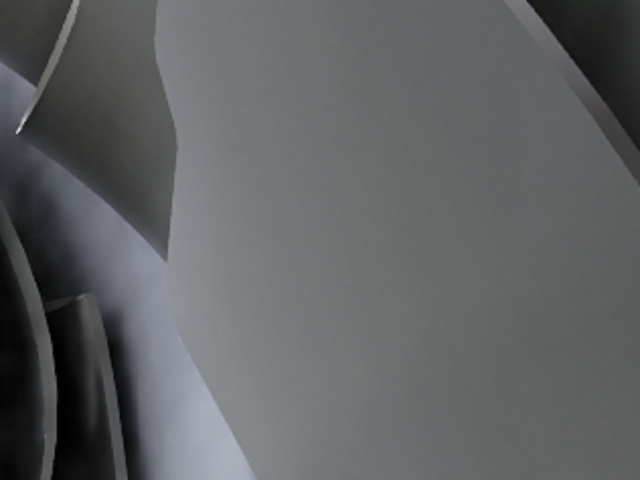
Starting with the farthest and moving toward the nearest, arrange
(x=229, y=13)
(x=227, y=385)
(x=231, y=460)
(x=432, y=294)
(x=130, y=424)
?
(x=130, y=424)
(x=231, y=460)
(x=227, y=385)
(x=229, y=13)
(x=432, y=294)

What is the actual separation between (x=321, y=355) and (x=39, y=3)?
9.6 centimetres

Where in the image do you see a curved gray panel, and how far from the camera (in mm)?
[632,444], 128 mm

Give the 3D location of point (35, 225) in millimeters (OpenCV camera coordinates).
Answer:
(-71, -4, 357)

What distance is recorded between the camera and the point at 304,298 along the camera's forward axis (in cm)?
19.4

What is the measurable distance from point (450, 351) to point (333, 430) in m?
0.046

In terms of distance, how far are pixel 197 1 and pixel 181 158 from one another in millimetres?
34

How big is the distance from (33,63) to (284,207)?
0.091m

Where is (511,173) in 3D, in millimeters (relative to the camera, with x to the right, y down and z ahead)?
(18, -6, 136)

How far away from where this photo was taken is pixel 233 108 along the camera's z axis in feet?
0.641

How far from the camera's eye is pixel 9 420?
12.65 inches

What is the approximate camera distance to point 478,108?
0.138m

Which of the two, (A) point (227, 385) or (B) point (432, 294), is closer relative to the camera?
(B) point (432, 294)

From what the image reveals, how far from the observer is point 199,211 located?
22.2 cm

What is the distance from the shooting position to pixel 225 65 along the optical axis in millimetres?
193

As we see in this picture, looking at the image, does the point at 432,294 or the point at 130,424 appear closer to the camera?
the point at 432,294

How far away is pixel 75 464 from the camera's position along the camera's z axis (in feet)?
1.043

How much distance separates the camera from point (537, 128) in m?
0.130
